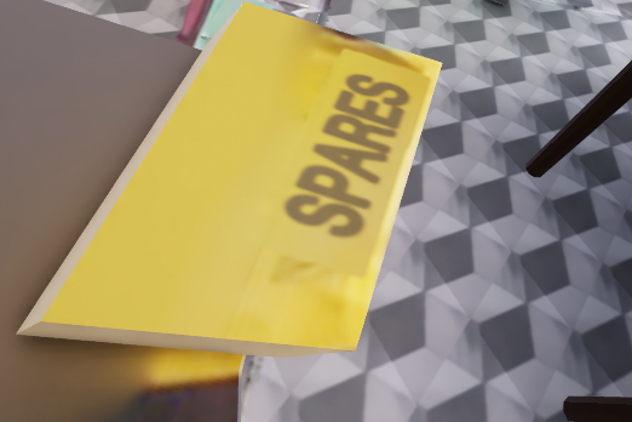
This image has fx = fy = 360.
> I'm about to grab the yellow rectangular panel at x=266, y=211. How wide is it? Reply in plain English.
Looks like 8 cm.
